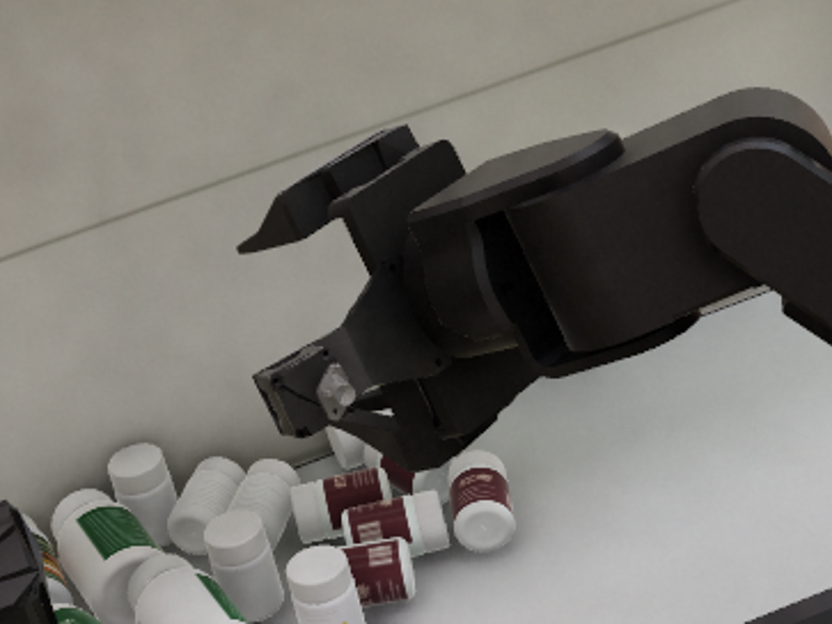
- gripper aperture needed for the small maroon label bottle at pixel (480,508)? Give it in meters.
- 0.032m wide.
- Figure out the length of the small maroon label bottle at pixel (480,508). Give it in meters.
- Best guess, 0.048m.
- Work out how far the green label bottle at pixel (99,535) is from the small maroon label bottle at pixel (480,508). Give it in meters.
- About 0.207m.
